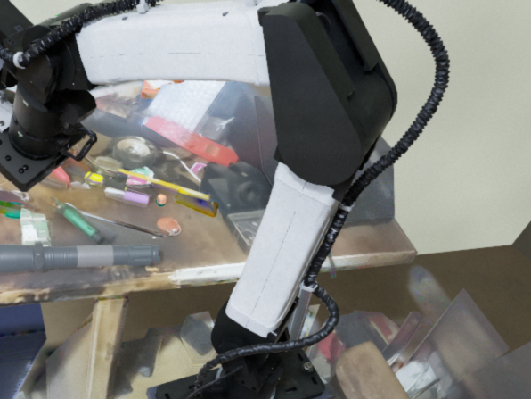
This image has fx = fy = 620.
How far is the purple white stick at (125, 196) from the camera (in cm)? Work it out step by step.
Real size ≈ 6.6 cm
Endpoints: (105, 191), (148, 202)
Apparent size = √((148 − 105)² + (202 − 191)²) = 44 px
Distance = focal length × real size / apparent size = 620 × 6.6 / 44 = 93.0 cm
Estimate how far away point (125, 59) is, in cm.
50.4
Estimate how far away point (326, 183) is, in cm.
45.4
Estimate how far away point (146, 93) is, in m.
1.123
